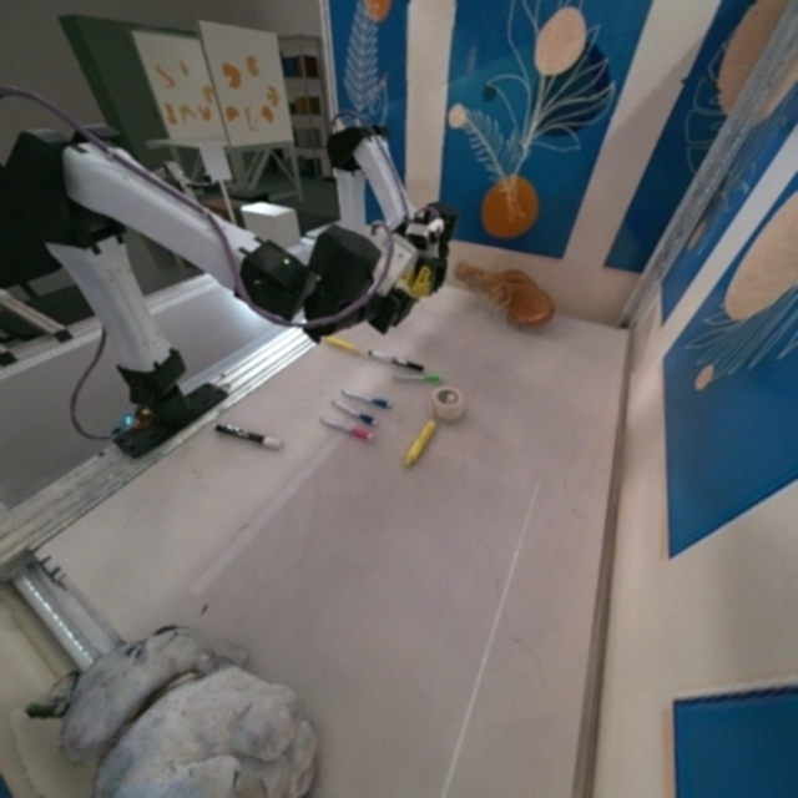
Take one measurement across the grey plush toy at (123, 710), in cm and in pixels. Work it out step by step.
Real span ≈ 24.9 cm
Edge pixels: (24, 710), (302, 710)
Span in pixels = 302 - 24 = 278 px
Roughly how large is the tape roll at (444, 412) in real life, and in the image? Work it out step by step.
Real span ≈ 7.7 cm
Edge pixels: (444, 422), (449, 386)
Span in pixels = √((449 - 444)² + (422 - 386)²) = 36 px
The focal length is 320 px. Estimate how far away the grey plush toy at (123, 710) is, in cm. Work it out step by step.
Depth = focal length · real span / span in pixels = 320 · 24.9 / 278 = 28.7 cm
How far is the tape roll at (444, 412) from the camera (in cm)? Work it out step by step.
Depth = focal length · real span / span in pixels = 320 · 7.7 / 36 = 68.4 cm
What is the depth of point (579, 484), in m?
0.552
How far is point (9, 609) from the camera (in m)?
0.426
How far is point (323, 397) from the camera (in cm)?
70.2
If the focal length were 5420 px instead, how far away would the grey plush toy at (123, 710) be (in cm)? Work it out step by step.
Depth = focal length · real span / span in pixels = 5420 · 24.9 / 278 = 485.5 cm
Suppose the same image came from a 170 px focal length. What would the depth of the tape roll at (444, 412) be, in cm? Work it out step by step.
Depth = focal length · real span / span in pixels = 170 · 7.7 / 36 = 36.4 cm
